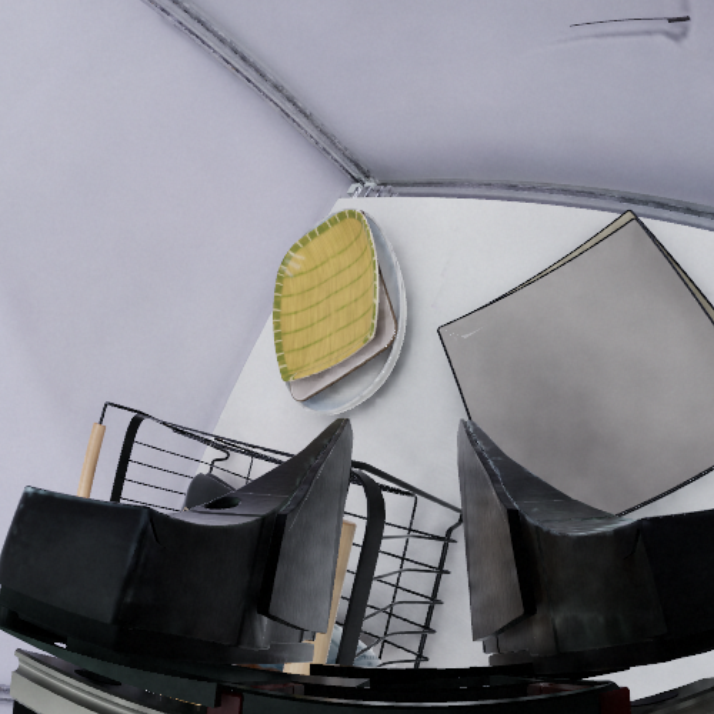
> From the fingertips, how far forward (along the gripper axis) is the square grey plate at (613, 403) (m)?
0.093m
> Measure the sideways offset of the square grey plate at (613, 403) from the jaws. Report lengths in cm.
right: 15.7cm
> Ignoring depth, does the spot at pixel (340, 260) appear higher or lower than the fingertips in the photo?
higher
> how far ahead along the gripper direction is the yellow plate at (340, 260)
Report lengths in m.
0.373m
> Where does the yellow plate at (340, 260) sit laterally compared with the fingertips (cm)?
left: 8.8cm
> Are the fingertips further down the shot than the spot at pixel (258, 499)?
no
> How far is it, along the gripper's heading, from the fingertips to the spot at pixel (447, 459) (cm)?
10.3cm
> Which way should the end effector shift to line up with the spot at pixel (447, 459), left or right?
right
